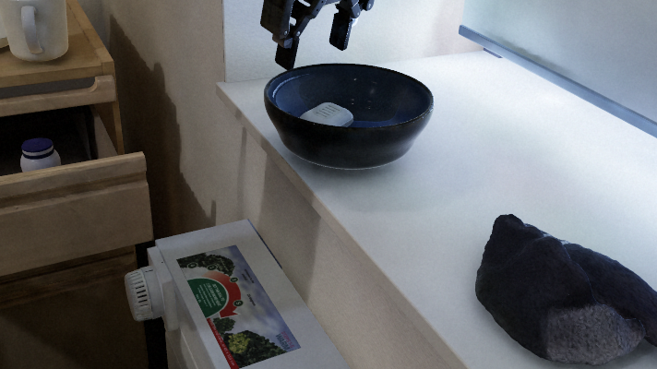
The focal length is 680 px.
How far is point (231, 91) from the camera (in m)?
0.883
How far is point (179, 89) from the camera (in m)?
1.139
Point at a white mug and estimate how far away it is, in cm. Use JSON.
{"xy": [44, 14], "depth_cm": 98.5}
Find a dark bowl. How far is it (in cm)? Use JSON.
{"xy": [374, 138], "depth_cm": 66.1}
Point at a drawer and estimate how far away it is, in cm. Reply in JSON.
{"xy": [55, 350], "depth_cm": 119.4}
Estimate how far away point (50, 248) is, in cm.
90.8
